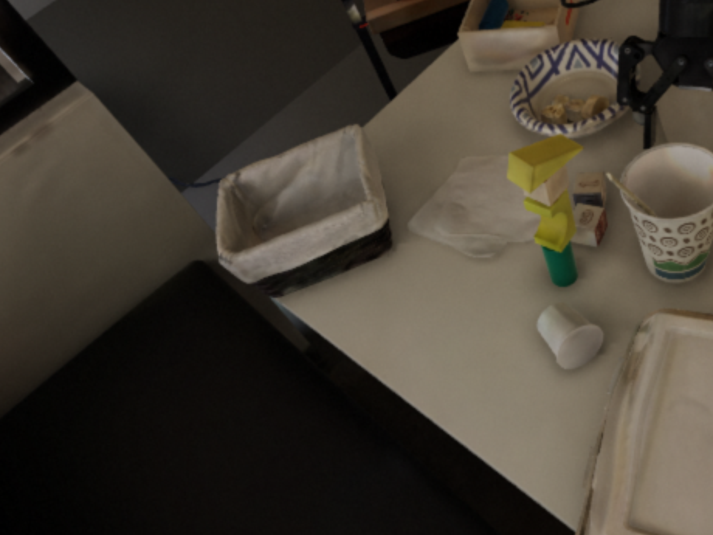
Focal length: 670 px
[request] What's the distance from my viewpoint to the basket seen at 287,248?
[reply] The camera is 72.9 cm from the basket seen at 287,248.
[request] Next, the distance between the patterned paper cup seen at 695,186 and the small white container seen at 588,338.
[reply] 17.2 cm or so.
[request] What's the distance to the white napkin seen at 475,247 from the camera position?
[reply] I'd estimate 72.4 cm.
[request] Depth estimate for the small white container seen at 588,338, please.
[reply] The depth is 57.5 cm.
[request] The yellow roof block seen at 546,162 is how far from the takeout container seen at 695,517?
[reply] They're about 28.6 cm apart.
[request] Distance of the patterned paper cup seen at 695,186 from the lens?
[reply] Close to 57.4 cm.
[request] quick check: the yellow roof block seen at 546,162 or the takeout container seen at 695,517 closer to cam?
[reply] That would be the takeout container.
[request] From where this photo was taken, how far away is the spot at pixel 335,112?
[reply] The camera is 221.1 cm from the spot at pixel 335,112.
